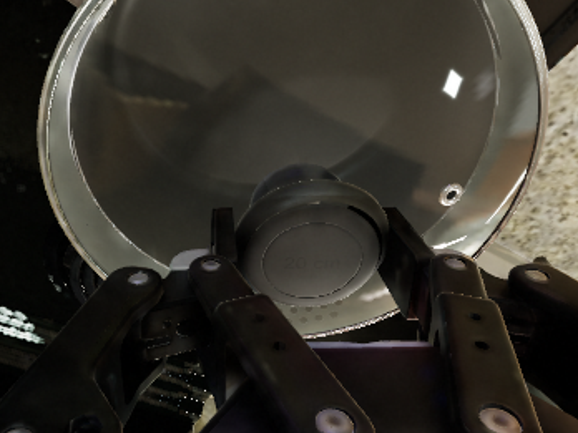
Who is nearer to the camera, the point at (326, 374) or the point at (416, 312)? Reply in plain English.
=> That's the point at (326, 374).
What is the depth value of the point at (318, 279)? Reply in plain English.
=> The point at (318, 279) sits about 159mm away.
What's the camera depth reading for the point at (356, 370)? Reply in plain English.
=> Depth: 94mm.
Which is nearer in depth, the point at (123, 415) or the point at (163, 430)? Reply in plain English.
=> It's the point at (123, 415).
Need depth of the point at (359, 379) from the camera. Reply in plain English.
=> Looks like 92mm.
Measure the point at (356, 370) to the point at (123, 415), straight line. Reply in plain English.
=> My estimate is 53mm.
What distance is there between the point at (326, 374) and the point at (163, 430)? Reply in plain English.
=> 501mm or so.
